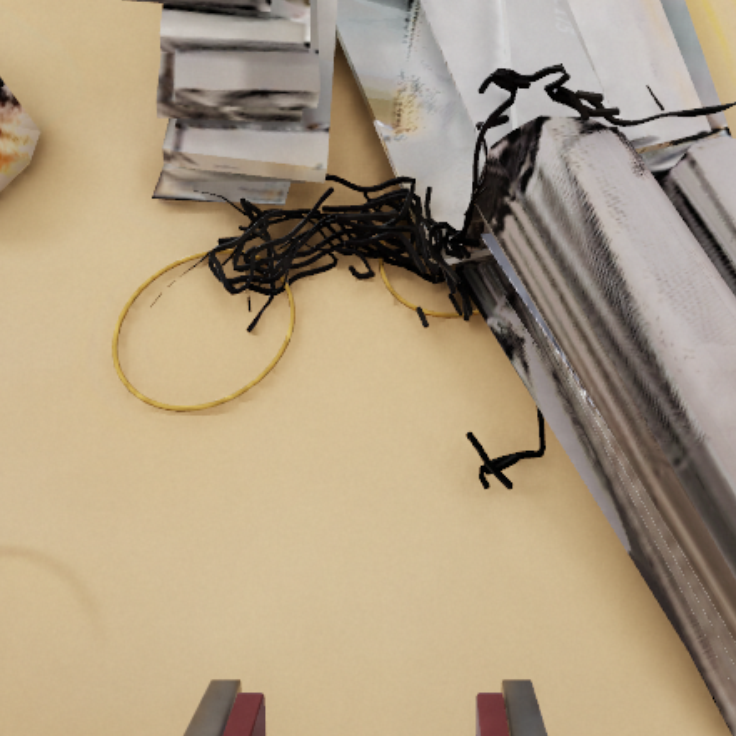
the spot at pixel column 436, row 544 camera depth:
20.6 cm
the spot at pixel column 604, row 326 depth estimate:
18.0 cm
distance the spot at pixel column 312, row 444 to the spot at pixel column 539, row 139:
9.2 cm
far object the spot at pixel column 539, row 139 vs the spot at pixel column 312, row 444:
the spot at pixel column 312, row 444
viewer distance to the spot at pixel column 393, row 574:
20.3 cm
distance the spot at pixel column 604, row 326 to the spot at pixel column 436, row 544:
6.6 cm
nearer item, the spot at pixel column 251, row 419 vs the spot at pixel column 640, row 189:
the spot at pixel column 640, row 189
